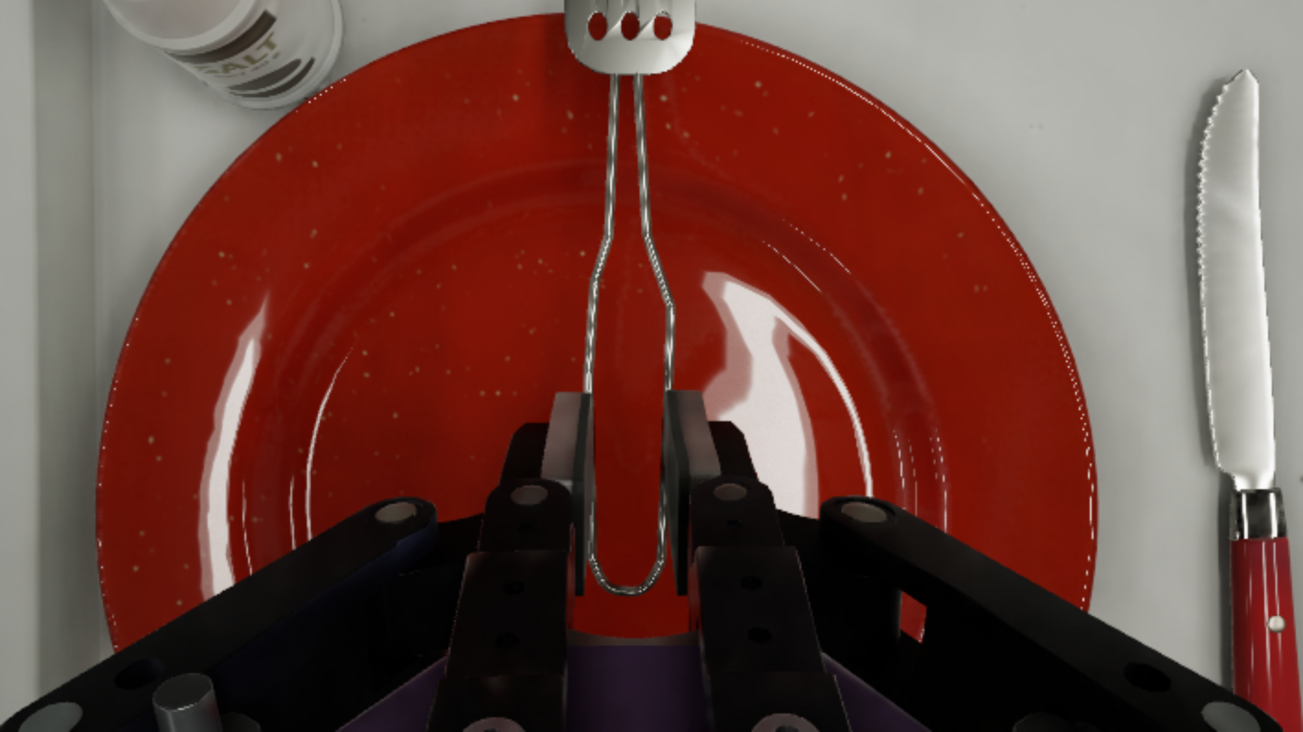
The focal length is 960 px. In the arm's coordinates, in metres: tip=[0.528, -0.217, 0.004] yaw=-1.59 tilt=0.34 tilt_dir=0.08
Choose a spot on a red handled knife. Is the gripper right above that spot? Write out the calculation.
Red handled knife: at (1232, 247)
Spot straight below the gripper: (637, 402)
Error right in the picture ≈ 0.157 m
Error up in the picture ≈ 0.041 m
Picture right, in the arm's axes = (cos(yaw), sin(yaw)) = (cos(-1.59), sin(-1.59)) = (-0.019, -1.000)
Picture up, in the arm's axes = (-sin(yaw), cos(yaw)) = (1.000, -0.019)
Move = error right * picture right + error up * picture up = 0.157 * (-0.019, -1.000) + 0.041 * (1.000, -0.019) = (0.038, -0.158) m
New position = tip + move = (0.528, -0.217) + (0.038, -0.158) = (0.566, -0.375) m
Length of the move = sqrt(0.038^2 + (-0.158)^2) = 0.163 m
Lined up (within 0.02 m)? 0.163 >= 0.02, so no
